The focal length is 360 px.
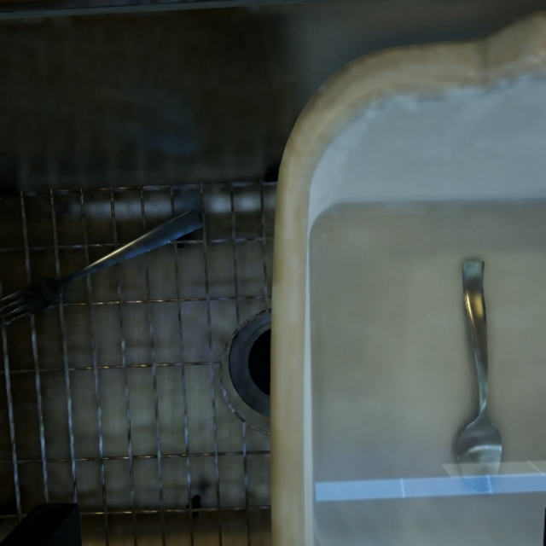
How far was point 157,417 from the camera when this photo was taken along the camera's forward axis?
0.329 meters

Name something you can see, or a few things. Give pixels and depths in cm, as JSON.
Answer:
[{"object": "fork", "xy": [164, 232], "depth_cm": 31.6}, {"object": "metal sink grid", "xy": [191, 506], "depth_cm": 33.4}]

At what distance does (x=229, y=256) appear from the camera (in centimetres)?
35.0

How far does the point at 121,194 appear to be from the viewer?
329mm

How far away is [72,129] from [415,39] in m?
0.191

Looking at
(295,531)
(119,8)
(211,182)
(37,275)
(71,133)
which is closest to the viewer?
(119,8)

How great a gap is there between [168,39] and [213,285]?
0.239 metres

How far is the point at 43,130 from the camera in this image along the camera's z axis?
0.700 ft

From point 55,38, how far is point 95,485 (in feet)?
1.275

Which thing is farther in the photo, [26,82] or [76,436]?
[76,436]

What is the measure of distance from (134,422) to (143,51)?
13.30 inches

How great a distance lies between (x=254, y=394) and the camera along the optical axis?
1.190ft

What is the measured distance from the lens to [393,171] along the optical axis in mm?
229

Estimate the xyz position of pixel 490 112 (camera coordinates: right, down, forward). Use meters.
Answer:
(0.094, -0.070, 0.155)

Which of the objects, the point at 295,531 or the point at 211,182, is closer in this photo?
the point at 295,531

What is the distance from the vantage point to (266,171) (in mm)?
315

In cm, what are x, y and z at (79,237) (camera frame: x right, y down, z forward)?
(-18.5, -3.4, 34.3)

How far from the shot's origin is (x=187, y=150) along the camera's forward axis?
10.09 inches
